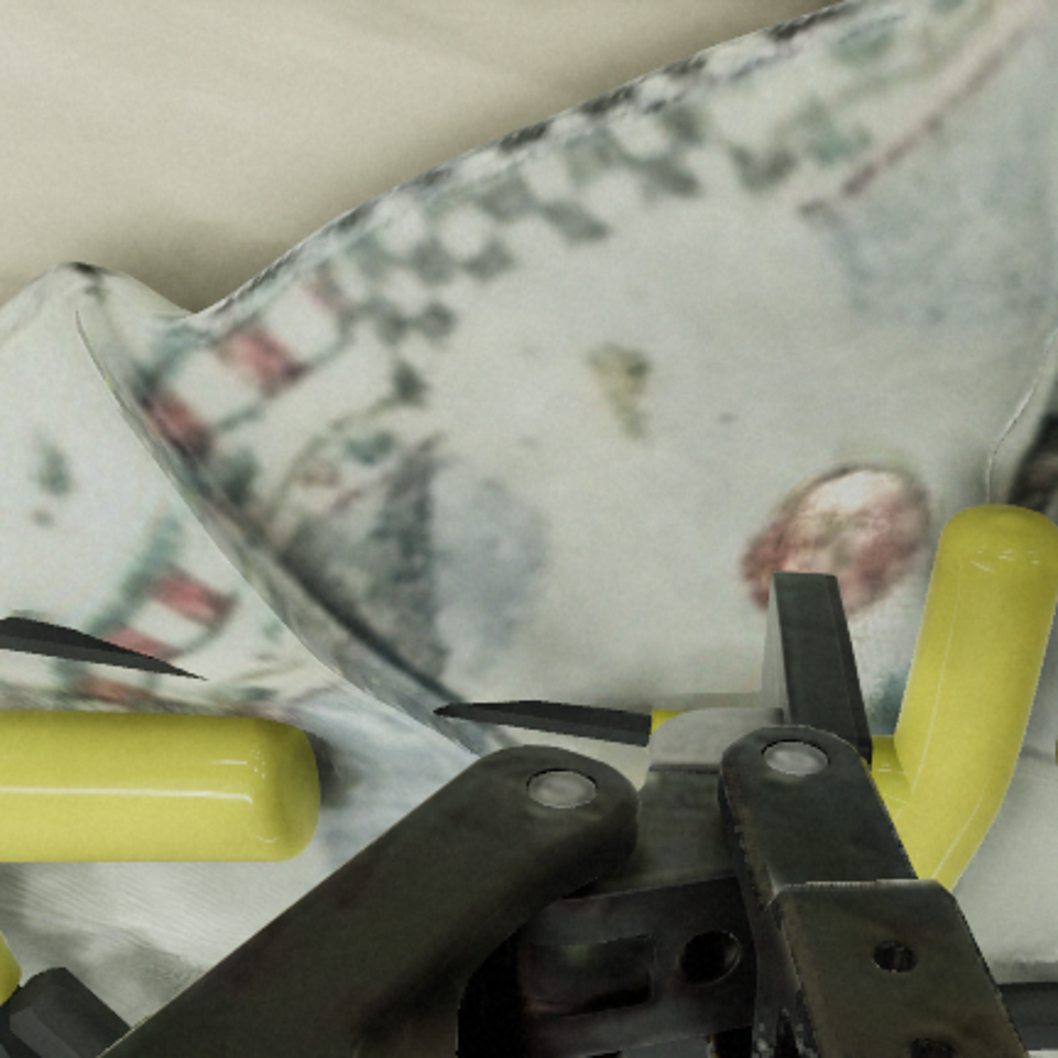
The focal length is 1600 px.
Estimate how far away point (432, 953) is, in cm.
10.2
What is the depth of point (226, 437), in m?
0.176
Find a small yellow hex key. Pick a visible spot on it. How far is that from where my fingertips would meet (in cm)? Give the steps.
Where the fingertips would meet: pixel (946, 664), depth ≈ 17.2 cm
Small yellow hex key: pixel (951, 809), depth ≈ 19.8 cm
Forward = object depth - fingertip depth = 19.8 - 17.2 = 2.6 cm
Right of the fingertips ≈ 0.5 cm
Down from the fingertips ≈ 2.0 cm
Total distance = √(forward² + right² + down²) = √(2.6² + 0.5² + 2.0²) = 3.3 cm
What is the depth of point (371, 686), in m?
0.188
